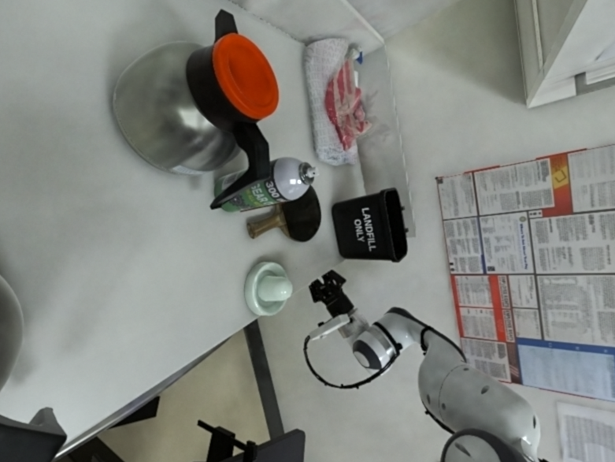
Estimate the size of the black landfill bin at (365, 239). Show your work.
Actual size: about 19.9 cm
Opposite edges: (335, 236), (404, 223)
Apparent size = sqrt((404 - 335)^2 + (236 - 223)^2) = 70 px
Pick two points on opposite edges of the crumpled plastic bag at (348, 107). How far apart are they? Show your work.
Actual size: about 19.9 cm
Opposite edges: (335, 75), (363, 140)
Apparent size = sqrt((363 - 335)^2 + (140 - 75)^2) = 71 px
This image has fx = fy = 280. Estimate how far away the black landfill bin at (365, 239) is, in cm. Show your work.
Depth = focal length * actual size / apparent size = 280 * 19.9 / 70 = 79.6 cm
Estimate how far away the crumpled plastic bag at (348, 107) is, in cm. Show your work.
Depth = focal length * actual size / apparent size = 280 * 19.9 / 71 = 78.5 cm
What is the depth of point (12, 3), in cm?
29.3
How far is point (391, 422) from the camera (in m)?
1.14
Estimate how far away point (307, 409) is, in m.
1.41
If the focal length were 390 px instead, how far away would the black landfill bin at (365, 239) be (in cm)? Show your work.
Depth = focal length * actual size / apparent size = 390 * 19.9 / 70 = 110.9 cm
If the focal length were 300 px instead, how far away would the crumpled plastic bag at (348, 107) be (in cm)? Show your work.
Depth = focal length * actual size / apparent size = 300 * 19.9 / 71 = 84.1 cm
